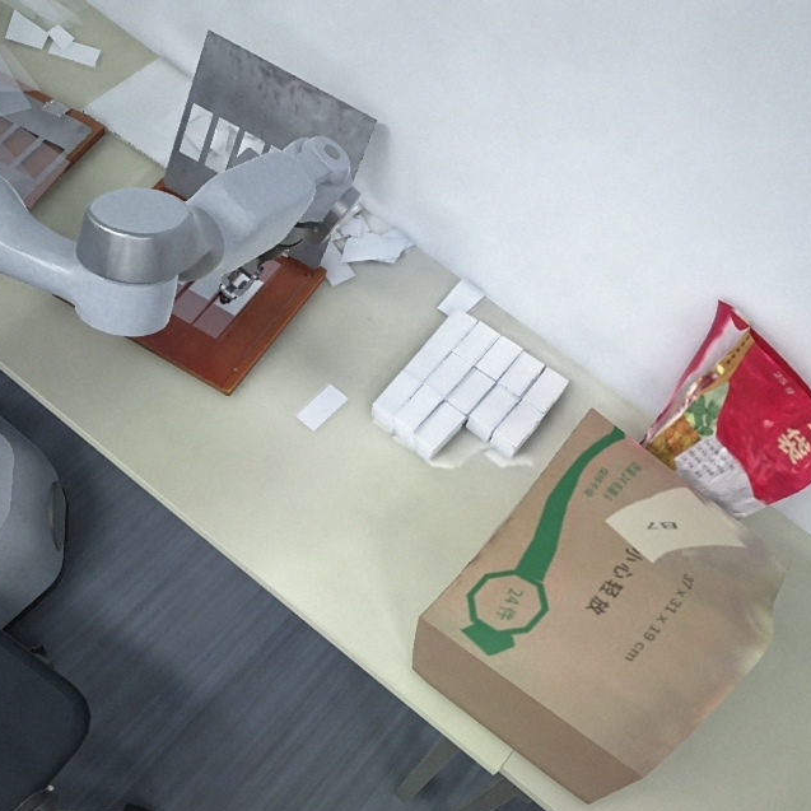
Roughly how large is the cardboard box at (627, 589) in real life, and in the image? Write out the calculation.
Real span ~ 39.8 cm
Opposite edges: (505, 743), (703, 495)
Span in the image = sqrt((703 - 505)**2 + (743 - 495)**2) = 317 px
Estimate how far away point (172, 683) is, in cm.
192.3
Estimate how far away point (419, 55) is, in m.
1.295
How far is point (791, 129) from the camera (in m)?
1.046
